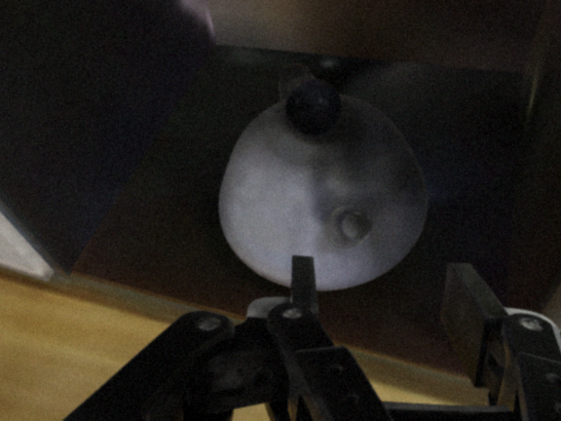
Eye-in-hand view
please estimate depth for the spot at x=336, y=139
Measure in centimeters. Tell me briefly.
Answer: Roughly 27.3 cm.
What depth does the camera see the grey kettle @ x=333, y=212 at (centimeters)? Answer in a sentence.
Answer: The depth is 26.1 cm.
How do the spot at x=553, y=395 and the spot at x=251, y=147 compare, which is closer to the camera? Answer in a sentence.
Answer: The spot at x=553, y=395 sits closer.
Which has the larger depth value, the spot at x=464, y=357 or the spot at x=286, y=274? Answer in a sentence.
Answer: The spot at x=286, y=274 is further away.
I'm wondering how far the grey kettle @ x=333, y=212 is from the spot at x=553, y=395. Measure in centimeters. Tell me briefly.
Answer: Around 17.7 cm.
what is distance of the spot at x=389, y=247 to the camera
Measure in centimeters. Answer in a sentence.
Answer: Its depth is about 28.3 cm.
